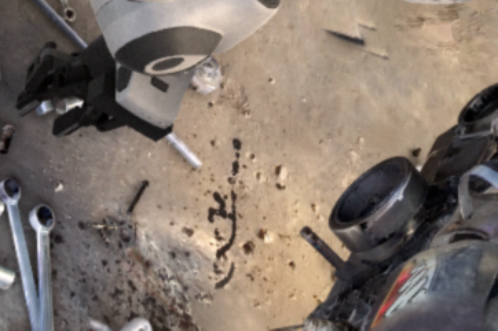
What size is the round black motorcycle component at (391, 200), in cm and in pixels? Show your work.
Physical size ≈ 10.6 cm
Edges: (345, 247), (419, 173)
Size in the image = √((419 − 345)² + (247 − 173)²) = 105 px
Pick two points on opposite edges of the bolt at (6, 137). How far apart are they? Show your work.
Physical size ≈ 3.2 cm
Edges: (3, 153), (10, 125)
Size in the image = √((10 − 3)² + (153 − 125)²) = 29 px
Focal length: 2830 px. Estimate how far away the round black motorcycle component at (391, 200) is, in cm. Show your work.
Depth = focal length × physical size / size in the image = 2830 × 10.6 / 105 = 285.7 cm
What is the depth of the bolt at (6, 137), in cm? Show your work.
Depth = focal length × physical size / size in the image = 2830 × 3.2 / 29 = 312.3 cm
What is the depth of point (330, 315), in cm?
286.2
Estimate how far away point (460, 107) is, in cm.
348.3
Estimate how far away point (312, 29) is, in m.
3.36
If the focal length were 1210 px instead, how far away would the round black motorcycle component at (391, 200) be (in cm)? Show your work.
Depth = focal length × physical size / size in the image = 1210 × 10.6 / 105 = 122.2 cm
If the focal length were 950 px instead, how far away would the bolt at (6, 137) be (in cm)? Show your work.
Depth = focal length × physical size / size in the image = 950 × 3.2 / 29 = 104.8 cm
